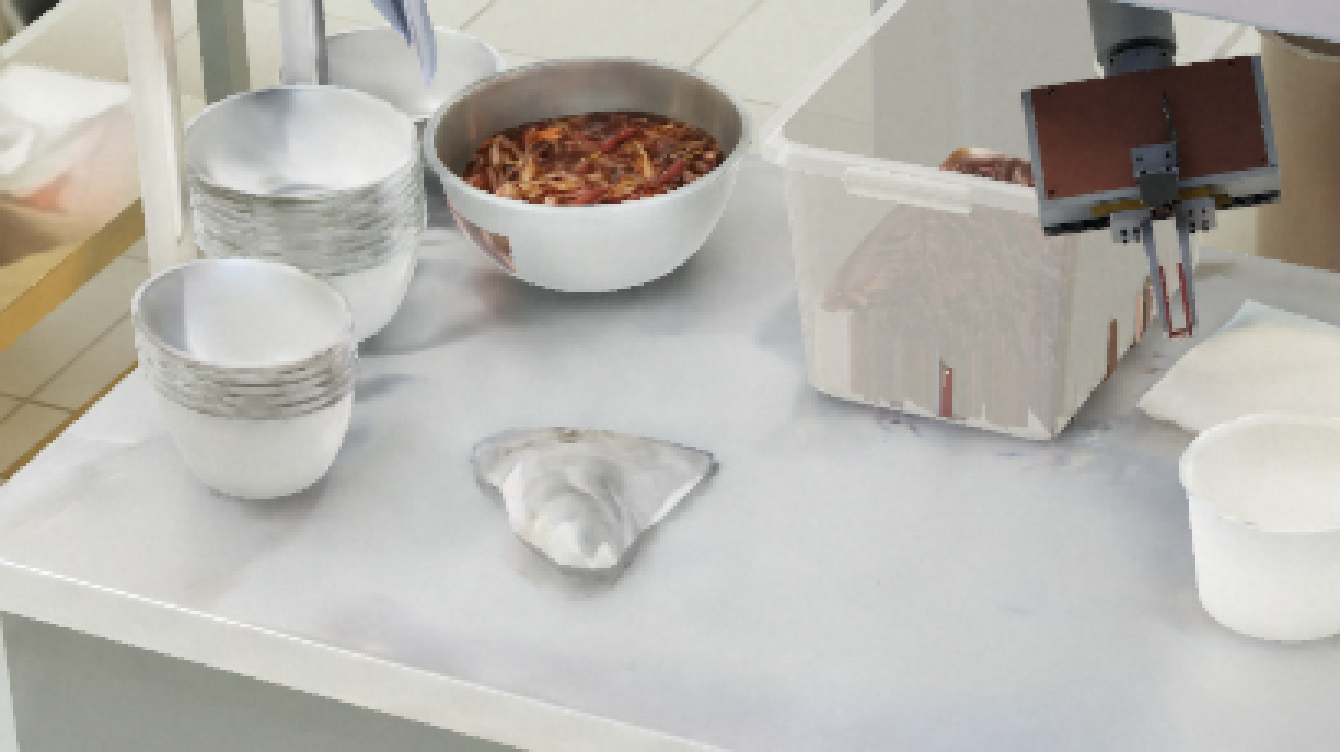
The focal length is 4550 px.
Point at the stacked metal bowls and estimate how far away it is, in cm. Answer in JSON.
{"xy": [182, 310], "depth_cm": 305.9}
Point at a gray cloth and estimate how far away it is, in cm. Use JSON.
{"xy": [582, 477], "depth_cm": 298.3}
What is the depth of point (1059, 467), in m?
3.04
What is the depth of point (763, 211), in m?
3.35
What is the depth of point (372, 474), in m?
3.05
